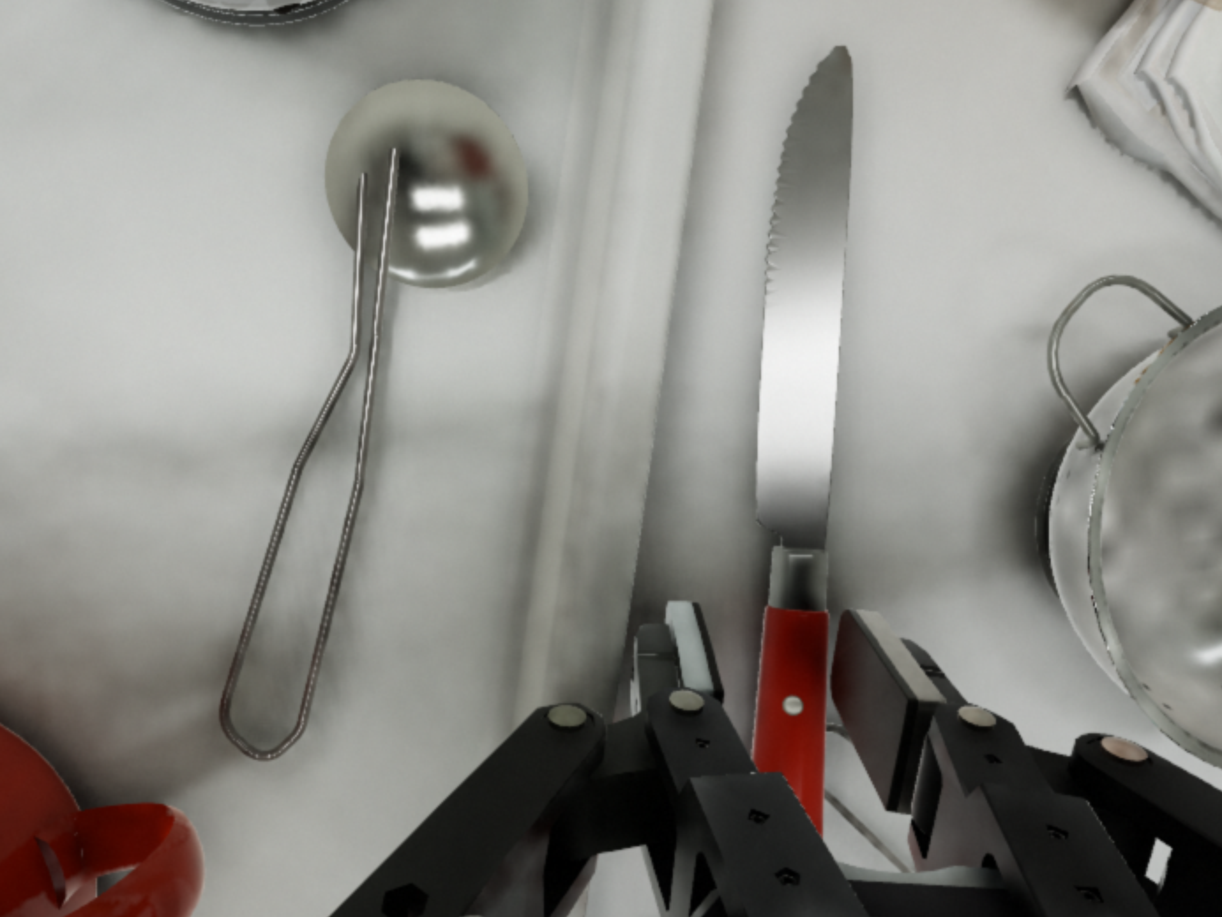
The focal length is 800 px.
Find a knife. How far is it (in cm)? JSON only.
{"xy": [786, 400], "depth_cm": 17.8}
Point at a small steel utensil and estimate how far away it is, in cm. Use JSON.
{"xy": [456, 188], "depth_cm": 15.9}
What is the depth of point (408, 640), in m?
0.166
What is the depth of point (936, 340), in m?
0.188
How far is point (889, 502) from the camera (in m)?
0.188
